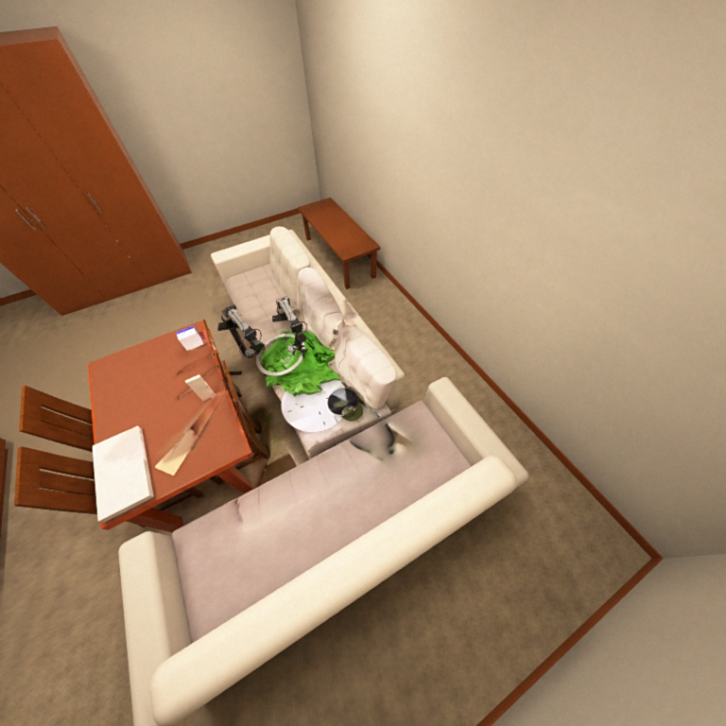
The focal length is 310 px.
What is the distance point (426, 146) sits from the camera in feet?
7.539

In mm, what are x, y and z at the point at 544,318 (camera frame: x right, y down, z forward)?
(1177, -290, 2023)

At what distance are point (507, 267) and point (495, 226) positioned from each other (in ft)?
0.904

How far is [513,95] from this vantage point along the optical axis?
1.619m

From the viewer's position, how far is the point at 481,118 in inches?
71.96

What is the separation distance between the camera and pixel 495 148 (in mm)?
1830

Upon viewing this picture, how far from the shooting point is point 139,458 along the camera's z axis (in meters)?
1.782

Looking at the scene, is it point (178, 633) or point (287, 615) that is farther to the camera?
point (178, 633)

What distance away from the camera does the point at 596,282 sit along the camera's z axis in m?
1.650

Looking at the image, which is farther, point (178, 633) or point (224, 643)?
point (178, 633)

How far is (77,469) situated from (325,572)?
163.7 cm

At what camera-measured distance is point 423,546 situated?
1428 mm

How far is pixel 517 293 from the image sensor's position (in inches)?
84.00

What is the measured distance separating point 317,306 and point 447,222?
1210 mm

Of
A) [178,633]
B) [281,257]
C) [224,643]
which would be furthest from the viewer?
[281,257]

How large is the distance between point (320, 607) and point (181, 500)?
4.795ft

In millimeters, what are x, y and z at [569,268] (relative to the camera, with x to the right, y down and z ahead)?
(1152, -525, 1745)

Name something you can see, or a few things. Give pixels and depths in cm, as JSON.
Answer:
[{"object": "white flat box", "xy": [125, 488], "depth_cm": 169.1}, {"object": "white round disc", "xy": [302, 422], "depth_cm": 216.9}, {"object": "cushion", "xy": [280, 243], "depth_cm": 276.4}, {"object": "green garment", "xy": [301, 380], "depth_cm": 234.9}]
